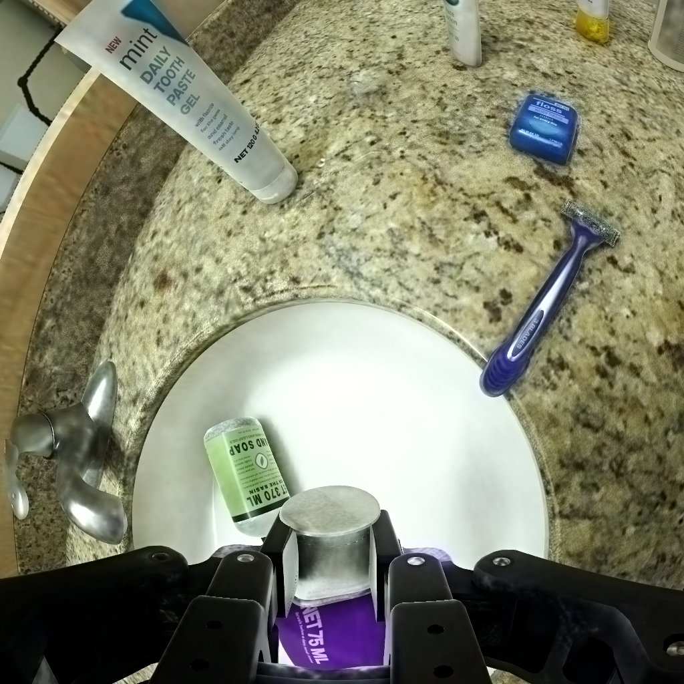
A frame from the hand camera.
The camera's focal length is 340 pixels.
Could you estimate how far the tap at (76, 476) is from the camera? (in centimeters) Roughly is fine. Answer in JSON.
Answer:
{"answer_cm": 19}
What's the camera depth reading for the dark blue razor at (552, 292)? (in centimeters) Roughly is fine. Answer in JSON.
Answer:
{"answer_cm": 14}
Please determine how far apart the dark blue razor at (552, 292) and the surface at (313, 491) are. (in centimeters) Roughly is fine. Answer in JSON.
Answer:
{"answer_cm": 14}
